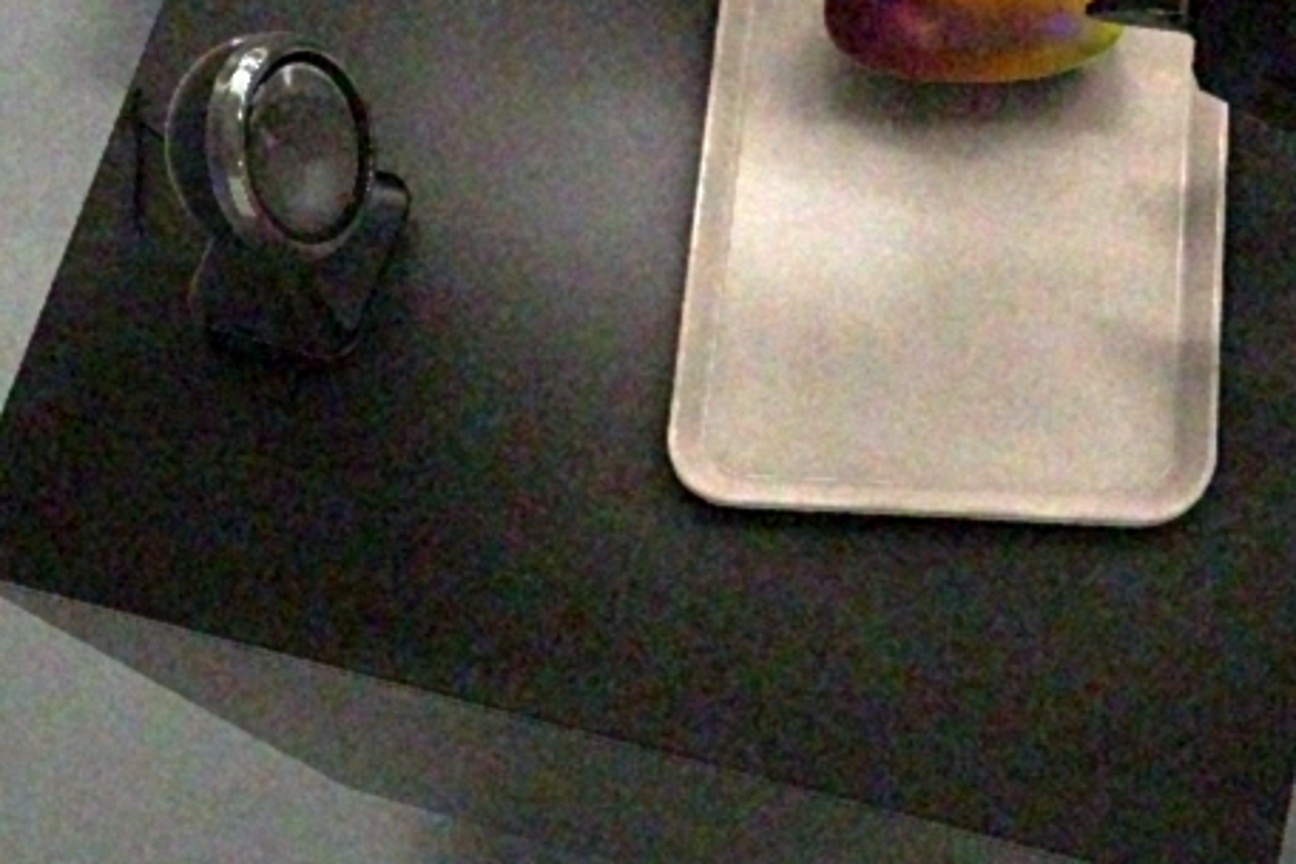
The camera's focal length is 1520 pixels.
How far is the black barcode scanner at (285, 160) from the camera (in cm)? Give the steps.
True size ≈ 15.0 cm
Edges: (266, 34), (316, 357)
Size in the image = √((316 − 266)² + (357 − 34)²) = 327 px
Depth = focal length × true size ÷ size in the image = 1520 × 15.0 ÷ 327 = 69.7 cm
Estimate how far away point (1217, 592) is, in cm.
63.4
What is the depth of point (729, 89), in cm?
73.2
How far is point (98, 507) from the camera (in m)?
0.751
